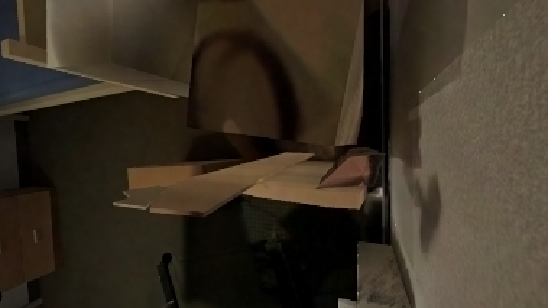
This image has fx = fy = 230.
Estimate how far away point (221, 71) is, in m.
0.26
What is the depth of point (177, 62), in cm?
73.4
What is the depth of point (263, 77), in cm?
24.2
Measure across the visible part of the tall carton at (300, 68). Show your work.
Real size ≈ 21.7 cm
Edges: (192, 66), (362, 70)
Size in pixels = √((362 − 192)² + (70 − 66)²) = 170 px
